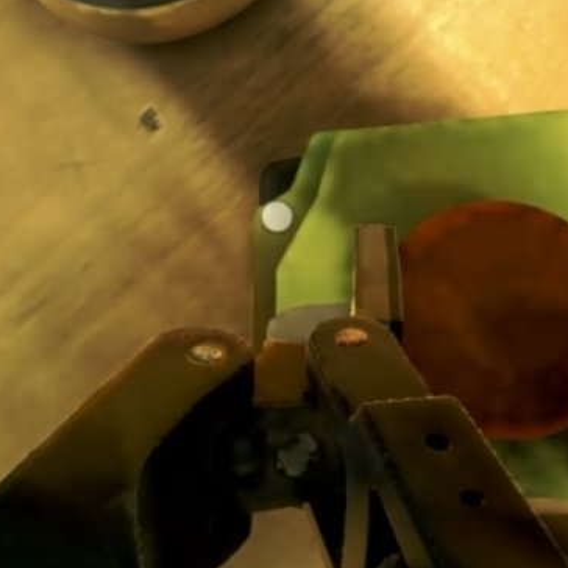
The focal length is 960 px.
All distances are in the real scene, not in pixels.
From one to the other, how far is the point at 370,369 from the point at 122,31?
164mm

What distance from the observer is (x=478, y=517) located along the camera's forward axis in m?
0.089

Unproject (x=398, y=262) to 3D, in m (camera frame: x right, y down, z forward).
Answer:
(0.018, -0.003, 0.152)

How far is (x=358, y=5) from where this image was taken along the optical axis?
258mm

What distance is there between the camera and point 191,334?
0.413 feet

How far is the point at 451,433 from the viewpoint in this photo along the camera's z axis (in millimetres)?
100

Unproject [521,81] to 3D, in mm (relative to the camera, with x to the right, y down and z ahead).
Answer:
(65, -55, 256)

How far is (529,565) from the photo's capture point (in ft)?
0.275

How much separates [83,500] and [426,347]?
0.074m

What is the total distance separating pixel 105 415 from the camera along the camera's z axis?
0.356ft

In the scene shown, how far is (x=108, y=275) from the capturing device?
25.8 cm

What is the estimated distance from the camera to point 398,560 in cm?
9.5

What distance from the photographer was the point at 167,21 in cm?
24.6

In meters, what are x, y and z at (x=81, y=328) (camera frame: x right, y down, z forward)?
(-0.053, 0.011, 0.258)
